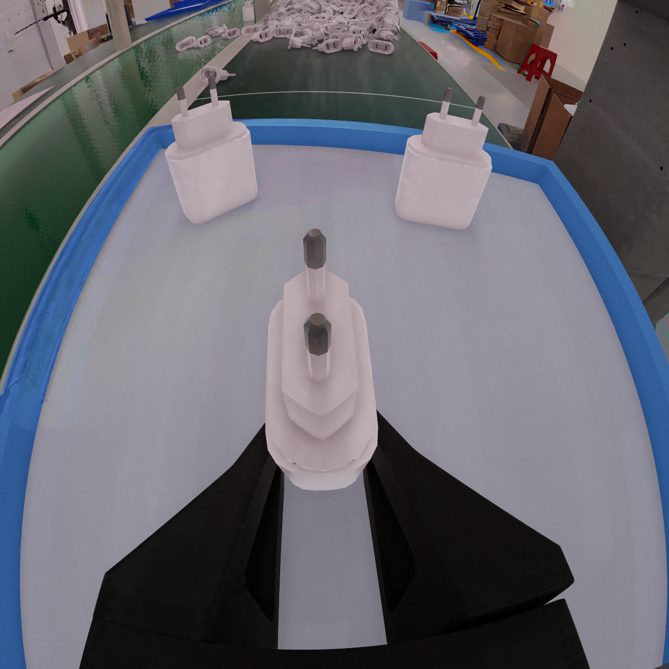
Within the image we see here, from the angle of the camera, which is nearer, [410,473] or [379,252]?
[410,473]

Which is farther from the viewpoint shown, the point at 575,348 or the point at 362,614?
the point at 575,348

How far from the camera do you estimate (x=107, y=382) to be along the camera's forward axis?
0.459 ft

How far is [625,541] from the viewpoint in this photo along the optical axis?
10.5 centimetres

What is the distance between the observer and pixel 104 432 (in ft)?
0.419

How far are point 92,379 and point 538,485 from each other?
8.34 inches

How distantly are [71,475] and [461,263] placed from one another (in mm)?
227

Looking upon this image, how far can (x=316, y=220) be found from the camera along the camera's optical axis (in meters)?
0.198

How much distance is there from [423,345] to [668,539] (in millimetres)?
181

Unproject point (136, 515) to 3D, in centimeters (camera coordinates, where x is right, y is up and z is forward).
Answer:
(-8.0, -7.3, 11.2)

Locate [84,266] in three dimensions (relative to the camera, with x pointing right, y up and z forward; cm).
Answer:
(-15.1, 4.1, 17.0)

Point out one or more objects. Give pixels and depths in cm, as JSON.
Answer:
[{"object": "white charger", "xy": [229, 174], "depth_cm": 17.9}]

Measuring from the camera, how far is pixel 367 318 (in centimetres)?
16.4

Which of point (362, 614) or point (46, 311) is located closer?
point (362, 614)

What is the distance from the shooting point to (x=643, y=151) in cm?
21.1

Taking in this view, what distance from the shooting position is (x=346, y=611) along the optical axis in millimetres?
99

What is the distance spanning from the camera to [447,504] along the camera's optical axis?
53 millimetres

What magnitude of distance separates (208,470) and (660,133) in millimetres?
433
